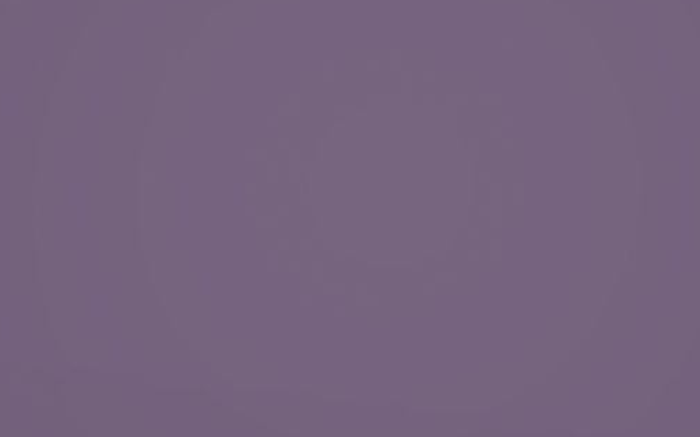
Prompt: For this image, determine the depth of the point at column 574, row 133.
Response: 0.532 m

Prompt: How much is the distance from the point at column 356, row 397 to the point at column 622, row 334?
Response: 0.103 m

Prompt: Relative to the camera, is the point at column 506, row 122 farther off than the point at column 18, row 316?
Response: Nope

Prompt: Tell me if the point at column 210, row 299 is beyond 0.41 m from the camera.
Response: Yep

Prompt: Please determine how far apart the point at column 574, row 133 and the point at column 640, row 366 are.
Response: 0.081 m

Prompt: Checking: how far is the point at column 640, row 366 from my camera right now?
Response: 0.542 m

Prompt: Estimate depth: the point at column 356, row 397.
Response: 0.587 m

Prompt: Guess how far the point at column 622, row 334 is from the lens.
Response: 0.542 m

